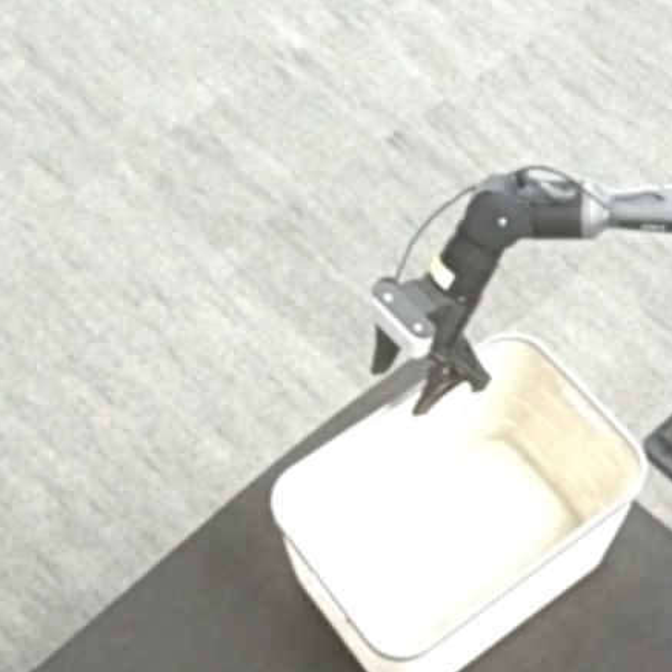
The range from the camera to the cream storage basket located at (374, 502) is 5.3 feet.
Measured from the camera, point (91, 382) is 8.5 feet away.
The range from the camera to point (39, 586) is 7.8 feet.
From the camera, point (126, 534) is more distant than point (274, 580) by 2.8 feet.
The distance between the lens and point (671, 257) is 9.0 feet.
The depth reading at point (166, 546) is 7.9 feet.
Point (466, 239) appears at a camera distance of 4.4 feet.
